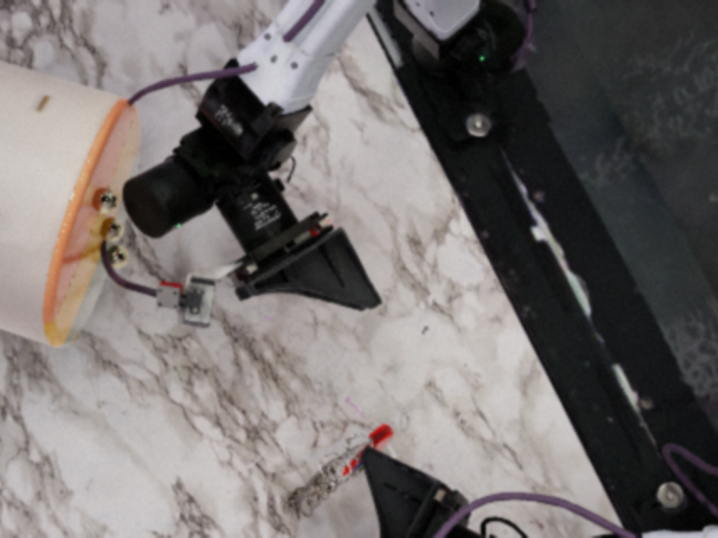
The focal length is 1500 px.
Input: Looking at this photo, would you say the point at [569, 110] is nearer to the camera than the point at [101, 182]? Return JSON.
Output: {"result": false}
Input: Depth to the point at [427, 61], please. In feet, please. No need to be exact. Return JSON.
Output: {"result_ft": 5}
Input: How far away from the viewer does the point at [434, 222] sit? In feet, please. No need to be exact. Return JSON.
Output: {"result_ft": 5}
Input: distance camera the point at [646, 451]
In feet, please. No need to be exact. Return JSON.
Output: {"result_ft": 5}
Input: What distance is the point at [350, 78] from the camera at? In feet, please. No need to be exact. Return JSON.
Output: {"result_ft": 5}
